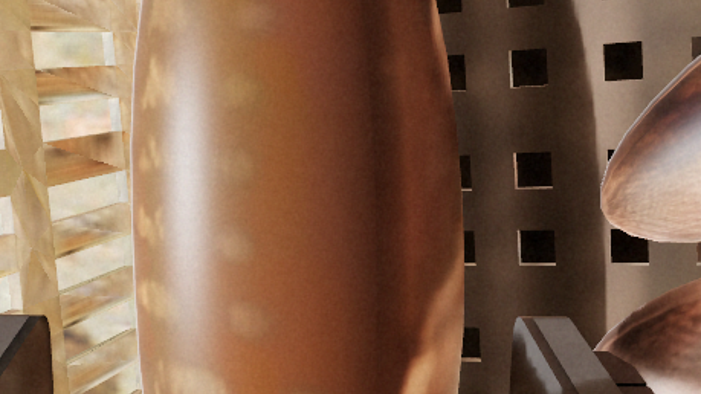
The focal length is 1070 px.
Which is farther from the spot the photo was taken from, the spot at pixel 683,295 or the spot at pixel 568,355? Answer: The spot at pixel 683,295 is the more distant one.
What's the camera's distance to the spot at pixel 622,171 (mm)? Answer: Roughly 217 millimetres from the viewpoint.
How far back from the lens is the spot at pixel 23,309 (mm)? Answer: Looks like 192 millimetres.
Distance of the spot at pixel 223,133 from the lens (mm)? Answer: Roughly 206 millimetres.
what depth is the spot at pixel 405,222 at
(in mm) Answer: I'd estimate 218 millimetres.
